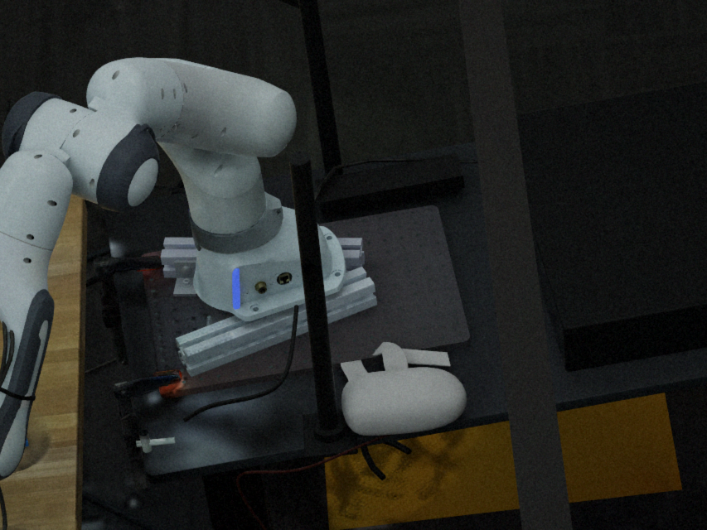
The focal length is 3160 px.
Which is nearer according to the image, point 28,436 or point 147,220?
point 28,436

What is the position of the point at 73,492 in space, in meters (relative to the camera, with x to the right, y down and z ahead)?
(-0.396, 0.322, 4.466)

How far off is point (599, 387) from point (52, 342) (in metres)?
0.823

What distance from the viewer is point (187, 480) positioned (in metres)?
4.702

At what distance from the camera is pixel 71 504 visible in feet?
14.596

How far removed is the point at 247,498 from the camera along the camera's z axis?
16.051 ft

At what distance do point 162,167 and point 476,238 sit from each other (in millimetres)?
1473

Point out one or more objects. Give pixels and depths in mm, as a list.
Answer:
- headset (414, 407): 4419 mm

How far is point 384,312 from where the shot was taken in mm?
4638

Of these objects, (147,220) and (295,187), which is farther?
(147,220)

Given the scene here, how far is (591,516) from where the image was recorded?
210.28 inches

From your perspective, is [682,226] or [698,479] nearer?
[682,226]

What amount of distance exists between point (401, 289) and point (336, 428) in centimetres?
29.7

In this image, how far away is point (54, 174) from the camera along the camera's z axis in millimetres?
4020

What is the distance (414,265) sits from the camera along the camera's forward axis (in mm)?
4706

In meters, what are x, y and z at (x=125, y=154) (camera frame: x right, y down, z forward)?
(-0.293, -0.142, 4.057)

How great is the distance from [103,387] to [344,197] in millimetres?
1050

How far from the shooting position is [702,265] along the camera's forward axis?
14.885ft
